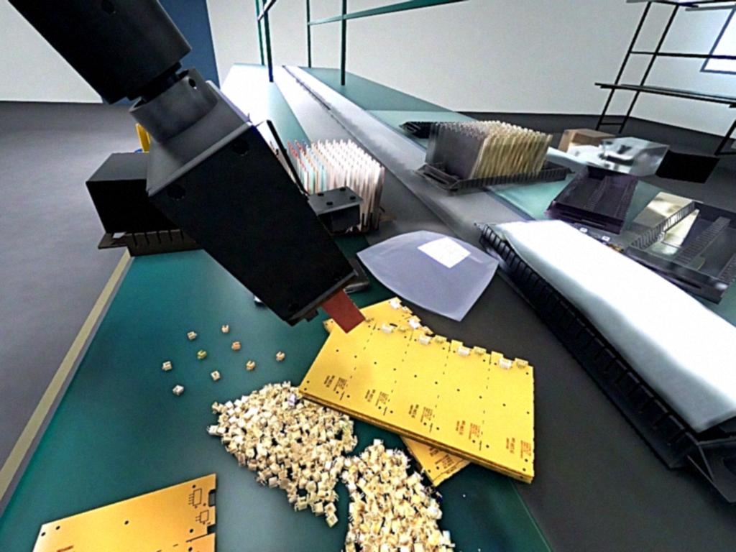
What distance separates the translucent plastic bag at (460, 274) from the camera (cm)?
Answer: About 49.5 cm
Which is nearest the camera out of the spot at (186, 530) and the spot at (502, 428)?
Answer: The spot at (186, 530)
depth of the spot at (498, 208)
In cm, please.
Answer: About 76.8 cm
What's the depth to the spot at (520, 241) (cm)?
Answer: About 56.9 cm
